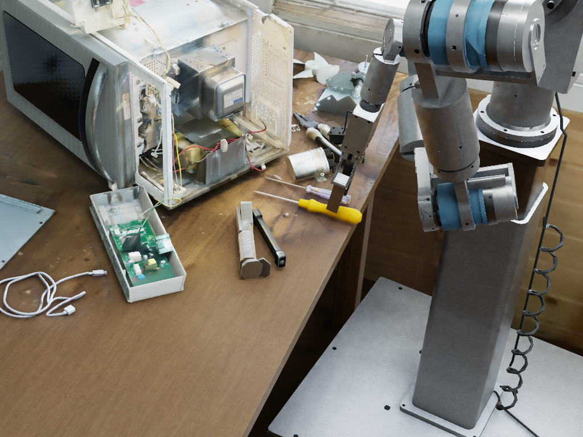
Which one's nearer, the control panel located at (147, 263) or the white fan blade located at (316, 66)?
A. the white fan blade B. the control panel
B
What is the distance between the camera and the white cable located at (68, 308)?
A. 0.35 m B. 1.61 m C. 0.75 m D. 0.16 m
B
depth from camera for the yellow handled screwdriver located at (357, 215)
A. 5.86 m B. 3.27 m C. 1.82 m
C
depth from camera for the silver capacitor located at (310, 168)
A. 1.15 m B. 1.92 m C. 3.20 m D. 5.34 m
B
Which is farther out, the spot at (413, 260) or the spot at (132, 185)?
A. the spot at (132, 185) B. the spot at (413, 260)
B
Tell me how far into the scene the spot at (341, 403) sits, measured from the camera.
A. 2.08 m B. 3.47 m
A
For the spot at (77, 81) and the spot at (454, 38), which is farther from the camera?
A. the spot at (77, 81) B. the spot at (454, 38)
A
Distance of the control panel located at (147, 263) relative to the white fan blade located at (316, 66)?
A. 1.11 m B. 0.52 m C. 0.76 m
C
